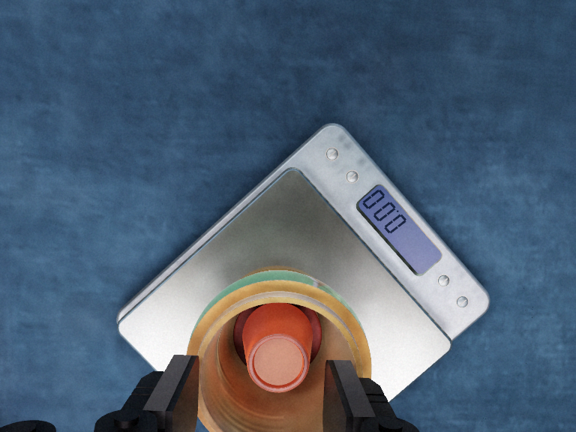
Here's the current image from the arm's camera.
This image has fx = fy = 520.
**Question:** Give the two-axis move, ignoring depth, that centers the gripper on the surface at column 44, row 239. (in cm) Leave out the unit. Positive means left and down.
**Answer:** (9.3, -3.3)

**Question:** left/right + up/down from the gripper axis to the surface at column 541, row 63
(in cm) Leave out the unit. Positive means left and down.
**Answer:** (-11.6, -10.7)

**Question:** Compute the x-y correction (end-effector frame, no approach) needed to point the gripper at the surface at column 388, row 56. (in cm) Leave out the unit. Positive means left and down.
**Answer:** (-5.2, -10.9)

**Question:** From the tips of the fingers, how far forward along the approach axis is the surface at column 44, row 239? (in cm) Leave out the unit.
**Answer:** 8.1

